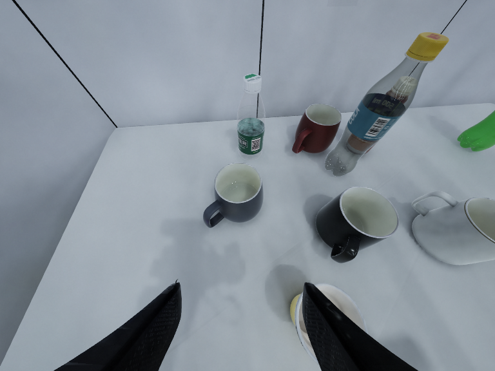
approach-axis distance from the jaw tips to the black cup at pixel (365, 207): 19.4 centimetres
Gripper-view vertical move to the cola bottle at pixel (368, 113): Up
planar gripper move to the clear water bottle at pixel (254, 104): 1.5 centimetres right / 18.6 centimetres up
